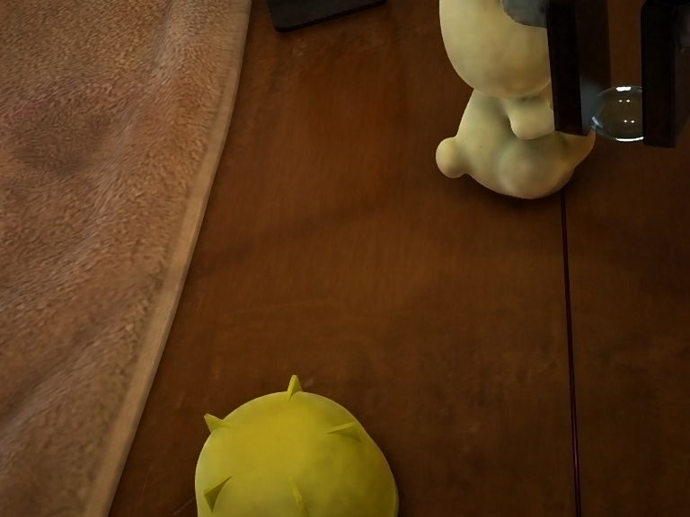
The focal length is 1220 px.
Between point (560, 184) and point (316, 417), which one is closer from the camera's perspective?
point (316, 417)

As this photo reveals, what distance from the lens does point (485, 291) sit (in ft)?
1.355

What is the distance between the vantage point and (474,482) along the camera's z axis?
0.356 meters

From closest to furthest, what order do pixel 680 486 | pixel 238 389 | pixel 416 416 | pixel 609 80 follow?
pixel 609 80, pixel 680 486, pixel 416 416, pixel 238 389

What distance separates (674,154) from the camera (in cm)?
44.4

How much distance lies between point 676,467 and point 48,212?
0.267 m

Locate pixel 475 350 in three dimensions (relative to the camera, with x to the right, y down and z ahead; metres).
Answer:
(0.042, 0.030, 0.394)

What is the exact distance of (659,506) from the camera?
33.6 cm

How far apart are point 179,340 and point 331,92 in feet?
0.482

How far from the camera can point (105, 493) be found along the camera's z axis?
0.379m

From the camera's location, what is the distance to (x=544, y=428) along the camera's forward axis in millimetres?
365

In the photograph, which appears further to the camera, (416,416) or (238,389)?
(238,389)

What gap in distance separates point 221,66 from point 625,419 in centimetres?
26.8

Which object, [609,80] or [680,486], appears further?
[680,486]

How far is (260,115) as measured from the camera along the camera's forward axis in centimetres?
52.1

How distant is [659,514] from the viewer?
334 millimetres

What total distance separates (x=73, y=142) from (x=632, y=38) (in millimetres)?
243

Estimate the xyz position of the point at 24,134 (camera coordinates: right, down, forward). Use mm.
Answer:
(-142, -55, 537)

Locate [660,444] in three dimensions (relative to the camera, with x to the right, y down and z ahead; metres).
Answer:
(0.091, 0.054, 0.351)

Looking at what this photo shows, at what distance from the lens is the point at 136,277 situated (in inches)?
17.50

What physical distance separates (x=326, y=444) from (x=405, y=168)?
0.546 ft

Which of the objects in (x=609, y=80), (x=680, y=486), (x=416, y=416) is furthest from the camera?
(x=416, y=416)

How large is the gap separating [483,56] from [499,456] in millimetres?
128
